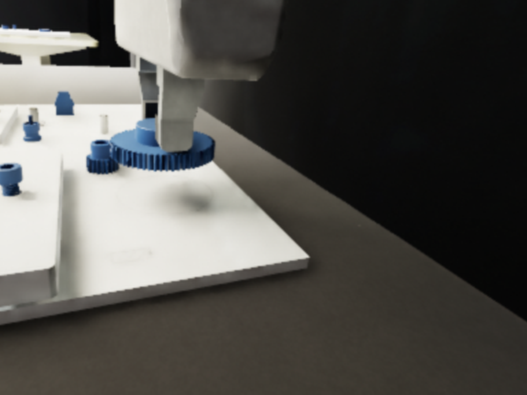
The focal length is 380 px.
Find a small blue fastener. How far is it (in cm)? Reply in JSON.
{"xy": [3, 177], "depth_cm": 19.0}
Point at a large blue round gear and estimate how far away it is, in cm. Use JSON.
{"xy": [140, 139], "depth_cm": 22.0}
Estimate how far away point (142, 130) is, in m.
0.218
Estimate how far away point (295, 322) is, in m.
0.151
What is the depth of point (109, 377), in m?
0.122
